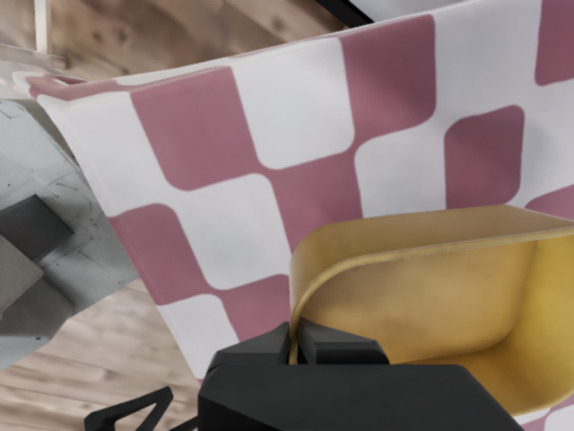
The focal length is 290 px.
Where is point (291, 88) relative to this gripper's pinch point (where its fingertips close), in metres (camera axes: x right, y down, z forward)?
(0.000, -0.147, 0.039)

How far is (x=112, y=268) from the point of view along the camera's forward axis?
77.4 cm

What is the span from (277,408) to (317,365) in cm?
1.4

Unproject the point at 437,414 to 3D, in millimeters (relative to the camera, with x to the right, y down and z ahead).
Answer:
(32, 42, 61)

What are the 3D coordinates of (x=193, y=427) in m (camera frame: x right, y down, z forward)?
(-0.113, 0.257, 0.347)

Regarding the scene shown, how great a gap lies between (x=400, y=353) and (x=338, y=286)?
71 millimetres

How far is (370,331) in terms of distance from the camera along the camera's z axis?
17.5 cm

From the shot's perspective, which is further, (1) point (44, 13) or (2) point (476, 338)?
(1) point (44, 13)

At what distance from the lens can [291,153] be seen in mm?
209

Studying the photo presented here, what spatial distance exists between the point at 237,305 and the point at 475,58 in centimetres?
26.5

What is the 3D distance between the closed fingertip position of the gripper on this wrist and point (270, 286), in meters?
0.096

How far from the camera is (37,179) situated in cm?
66.5

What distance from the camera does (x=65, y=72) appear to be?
2.628ft

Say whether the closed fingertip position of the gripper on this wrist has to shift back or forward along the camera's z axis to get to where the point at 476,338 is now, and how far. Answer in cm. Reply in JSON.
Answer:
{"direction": "forward", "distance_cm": 3.8}

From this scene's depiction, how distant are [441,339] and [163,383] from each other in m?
1.414

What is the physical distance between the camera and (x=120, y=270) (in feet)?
2.559

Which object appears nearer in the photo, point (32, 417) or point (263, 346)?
point (263, 346)

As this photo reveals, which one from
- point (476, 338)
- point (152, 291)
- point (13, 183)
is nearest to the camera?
point (476, 338)

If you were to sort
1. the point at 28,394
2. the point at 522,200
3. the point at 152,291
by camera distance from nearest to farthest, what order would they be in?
the point at 152,291 → the point at 522,200 → the point at 28,394

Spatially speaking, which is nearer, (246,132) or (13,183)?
(246,132)

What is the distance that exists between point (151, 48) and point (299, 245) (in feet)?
3.000

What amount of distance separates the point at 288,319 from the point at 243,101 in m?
0.189

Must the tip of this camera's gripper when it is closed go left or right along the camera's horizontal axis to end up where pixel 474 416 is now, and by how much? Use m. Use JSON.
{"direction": "right", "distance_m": 0.036}

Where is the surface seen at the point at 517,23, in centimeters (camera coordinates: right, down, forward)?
(16.2, -13.4, 20.1)

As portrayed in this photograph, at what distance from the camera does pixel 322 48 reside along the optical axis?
18.7 cm

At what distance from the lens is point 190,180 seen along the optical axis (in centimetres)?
20.4

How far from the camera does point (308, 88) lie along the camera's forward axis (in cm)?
19.4
